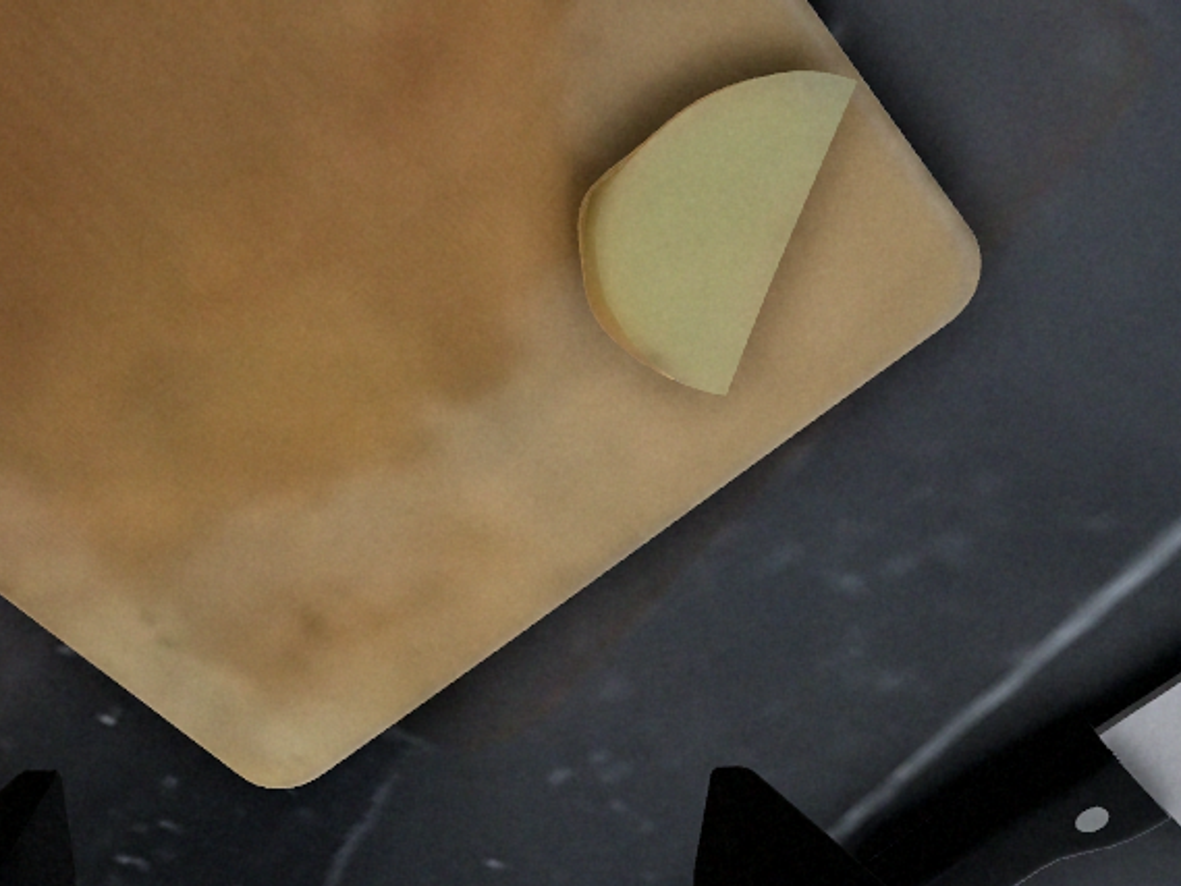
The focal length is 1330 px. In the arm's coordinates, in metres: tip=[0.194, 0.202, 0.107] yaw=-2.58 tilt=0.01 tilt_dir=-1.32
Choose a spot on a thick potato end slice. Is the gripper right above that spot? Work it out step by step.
Thick potato end slice: at (673, 233)
Where the gripper would land: (380, 307)
Offset right in the picture ≈ 0.043 m
Offset up in the picture ≈ 0.017 m
Picture right, in the arm's axes = (cos(yaw), sin(yaw)) = (cos(-2.58), sin(-2.58)) = (-0.846, -0.533)
Picture up, in the arm's axes = (-sin(yaw), cos(yaw)) = (0.533, -0.846)
Move = offset right × picture right + offset up × picture up = 0.043 × (-0.846, -0.533) + 0.017 × (0.533, -0.846) = (-0.027, -0.037) m
Target = tip + move = (0.194, 0.202) + (-0.027, -0.037) = (0.167, 0.165) m
Length of the move = √((-0.027)² + (-0.037)²) = 0.046 m
Lined up (within 0.02 m)? 0.046 ≥ 0.02, so no
